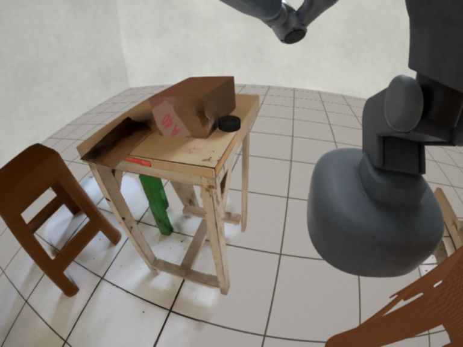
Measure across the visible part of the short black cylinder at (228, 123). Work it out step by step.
Physical size ≈ 3.9 cm
Edges: (218, 123), (240, 123)
Size in pixels = 240 - 218 = 22 px
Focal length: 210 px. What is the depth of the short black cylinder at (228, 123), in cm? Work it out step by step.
Depth = focal length * physical size / size in pixels = 210 * 3.9 / 22 = 37.2 cm
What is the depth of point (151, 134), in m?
0.39
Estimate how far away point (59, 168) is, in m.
0.54
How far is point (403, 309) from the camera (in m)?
0.25
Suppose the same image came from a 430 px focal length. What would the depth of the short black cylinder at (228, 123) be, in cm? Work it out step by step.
Depth = focal length * physical size / size in pixels = 430 * 3.9 / 22 = 76.2 cm
